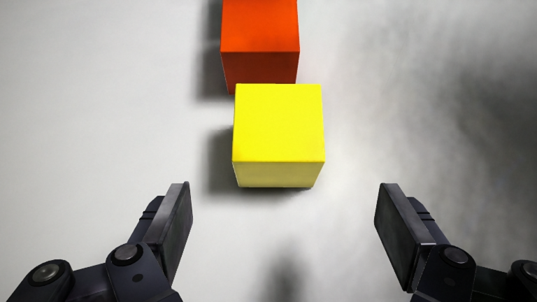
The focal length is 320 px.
- Q: in the gripper frame, how should the end effector translate to align with the yellow block at [263, 157]? Answer in a sentence.
- The lateral and vertical move bringing the gripper in line with the yellow block at [263, 157] is 0.009 m to the left and 0.001 m up.
- The surface at [314, 175] — left of the gripper or not? Return a boolean.
- false
- The surface at [314, 175] — how far ahead of the fingertips along the approach axis? Answer in a sentence.
- The forward offset of the surface at [314, 175] from the gripper's fingertips along the tool axis is 0.042 m.
- How far is the fingertip position from the surface at [398, 87]? Reply in plain English.
- Straight-line range from the fingertips to the surface at [398, 87]: 0.152 m.
- How far is it from the fingertips to the surface at [284, 256]? Answer in a sentence.
- The straight-line distance between the gripper tips and the surface at [284, 256] is 0.072 m.
- Going 0.01 m along the direction the fingers point: short of the yellow block at [263, 157] still? Return a boolean.
- true
